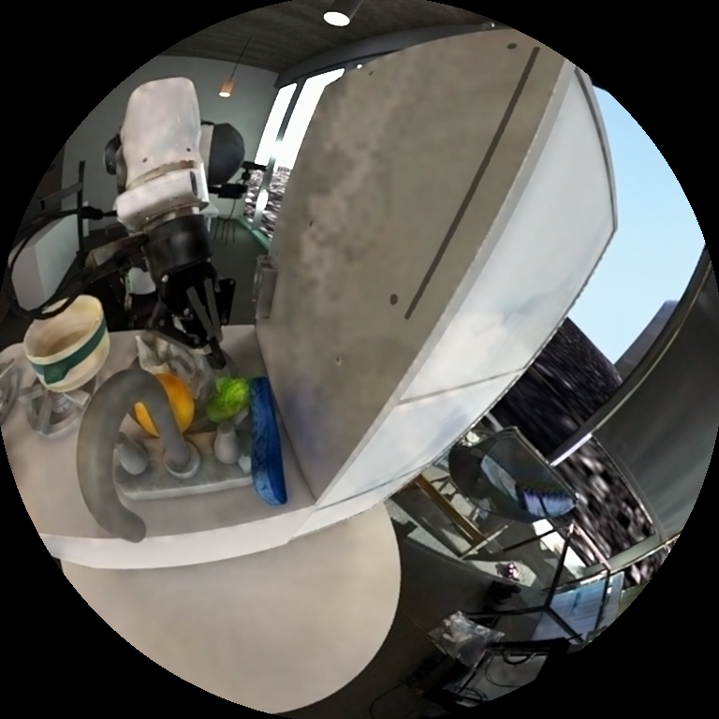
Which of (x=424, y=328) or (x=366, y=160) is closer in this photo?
(x=424, y=328)

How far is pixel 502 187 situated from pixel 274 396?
1.017 feet

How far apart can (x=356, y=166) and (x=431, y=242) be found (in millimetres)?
92

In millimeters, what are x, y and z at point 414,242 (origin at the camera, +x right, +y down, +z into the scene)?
(24, -51, 101)

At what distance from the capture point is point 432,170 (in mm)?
86

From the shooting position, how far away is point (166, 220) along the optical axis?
0.156 metres

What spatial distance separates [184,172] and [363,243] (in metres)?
0.147

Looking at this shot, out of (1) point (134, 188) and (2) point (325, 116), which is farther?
(2) point (325, 116)

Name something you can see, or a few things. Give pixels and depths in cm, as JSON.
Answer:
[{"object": "chair", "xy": [499, 491], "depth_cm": 95.3}, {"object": "white pot", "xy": [81, 325], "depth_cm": 19.4}, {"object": "blue sponge", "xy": [263, 434], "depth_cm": 20.0}]

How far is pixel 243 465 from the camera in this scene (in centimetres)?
21.1

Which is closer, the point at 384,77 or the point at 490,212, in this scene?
the point at 490,212

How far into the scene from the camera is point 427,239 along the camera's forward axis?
0.311 ft

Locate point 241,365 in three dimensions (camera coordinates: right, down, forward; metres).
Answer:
(-0.164, 0.008, 0.323)

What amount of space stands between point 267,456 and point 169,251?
0.661ft

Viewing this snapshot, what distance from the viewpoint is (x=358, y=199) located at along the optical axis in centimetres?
13.3

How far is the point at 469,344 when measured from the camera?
0.143m

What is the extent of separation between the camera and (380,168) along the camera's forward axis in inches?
4.44

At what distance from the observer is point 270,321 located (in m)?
0.305
